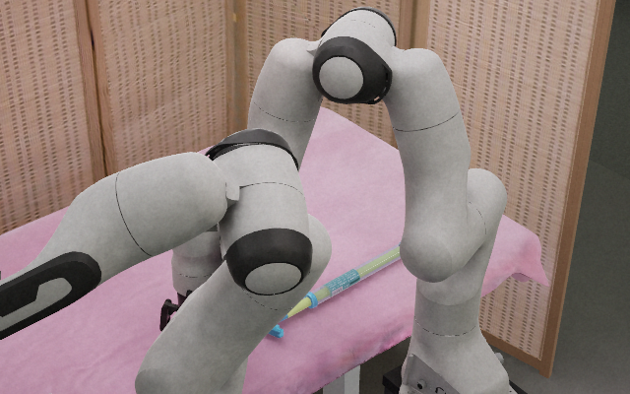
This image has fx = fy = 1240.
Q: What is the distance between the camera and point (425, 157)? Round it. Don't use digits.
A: One hundred ninety-one centimetres
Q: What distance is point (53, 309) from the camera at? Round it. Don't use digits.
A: One hundred forty-five centimetres
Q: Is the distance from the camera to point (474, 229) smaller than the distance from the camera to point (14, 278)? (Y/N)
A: N
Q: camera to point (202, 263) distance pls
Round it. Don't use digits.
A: Two hundred ten centimetres
